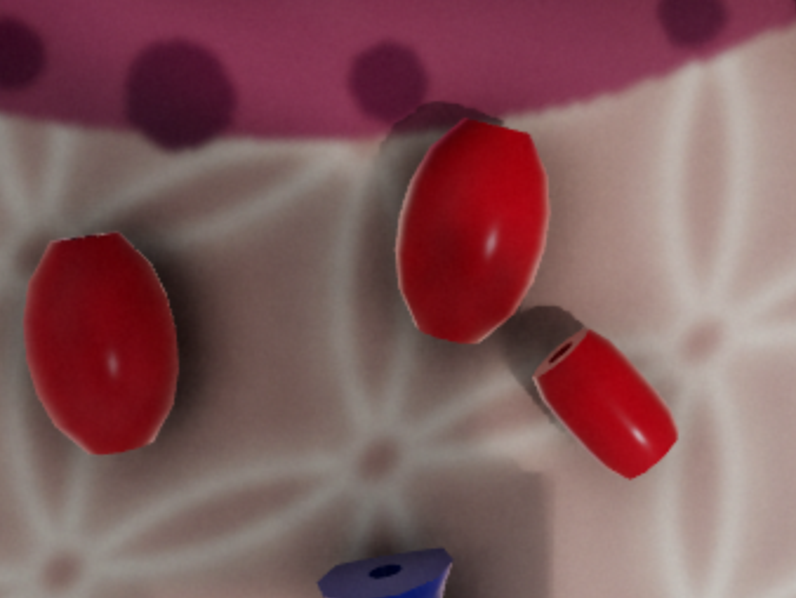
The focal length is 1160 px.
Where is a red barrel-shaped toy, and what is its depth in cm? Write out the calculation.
Location: (462, 255)
Endpoints: (445, 338), (499, 125)
Size in the image = sqrt((499 - 445)^2 + (338 - 125)^2) = 220 px
Physical size ≈ 2.3 cm
Depth = focal length * physical size / size in the image = 1160 * 2.3 / 220 = 12.1 cm
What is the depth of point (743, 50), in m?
0.131
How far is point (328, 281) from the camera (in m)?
0.134
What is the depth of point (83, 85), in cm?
13.0
